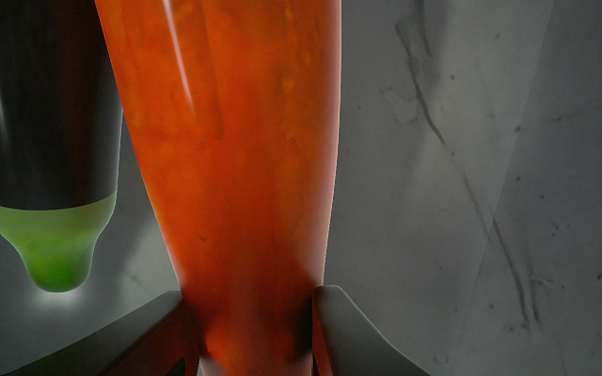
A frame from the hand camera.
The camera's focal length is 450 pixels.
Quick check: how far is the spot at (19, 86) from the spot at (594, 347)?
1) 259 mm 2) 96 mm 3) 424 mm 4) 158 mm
4
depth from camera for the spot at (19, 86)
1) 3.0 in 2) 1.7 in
1
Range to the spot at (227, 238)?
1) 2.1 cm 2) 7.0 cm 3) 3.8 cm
2
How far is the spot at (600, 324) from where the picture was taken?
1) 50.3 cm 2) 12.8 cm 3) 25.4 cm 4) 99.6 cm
2
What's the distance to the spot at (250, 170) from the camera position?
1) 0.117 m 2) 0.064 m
2
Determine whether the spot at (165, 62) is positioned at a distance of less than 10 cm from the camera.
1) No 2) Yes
2
